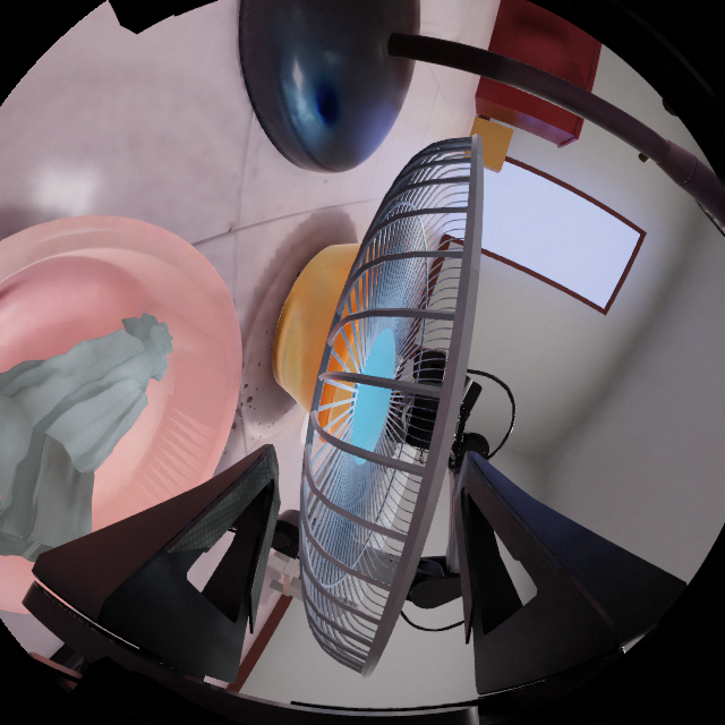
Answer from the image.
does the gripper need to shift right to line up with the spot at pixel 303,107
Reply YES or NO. NO
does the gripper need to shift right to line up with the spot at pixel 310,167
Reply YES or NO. NO
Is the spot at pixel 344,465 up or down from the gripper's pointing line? down
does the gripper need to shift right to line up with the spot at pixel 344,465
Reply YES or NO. NO
